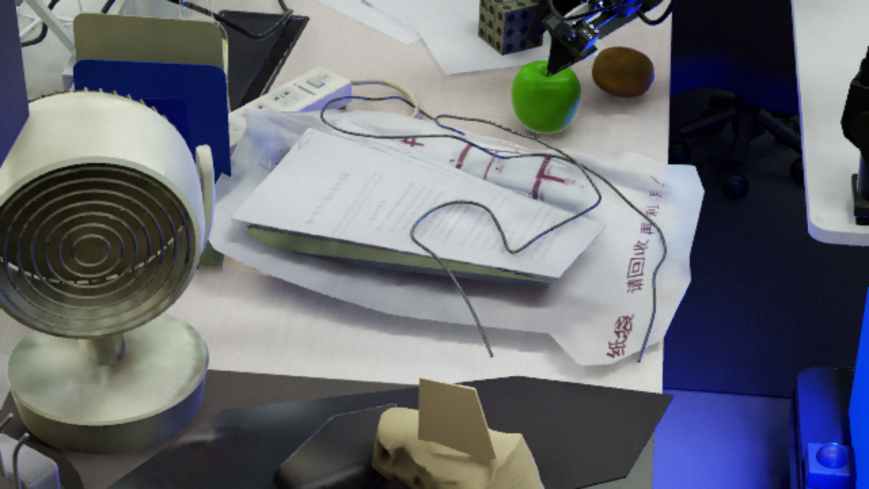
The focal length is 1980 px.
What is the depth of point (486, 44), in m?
2.379
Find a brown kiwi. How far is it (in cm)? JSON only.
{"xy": [610, 72], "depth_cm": 224.5}
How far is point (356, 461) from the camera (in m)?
1.661
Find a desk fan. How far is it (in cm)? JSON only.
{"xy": [98, 209], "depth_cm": 170.8}
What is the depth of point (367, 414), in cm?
171.4
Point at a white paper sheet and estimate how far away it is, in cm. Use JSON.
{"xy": [399, 15], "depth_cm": 243.8}
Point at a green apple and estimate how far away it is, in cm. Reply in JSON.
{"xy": [545, 110], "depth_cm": 216.5}
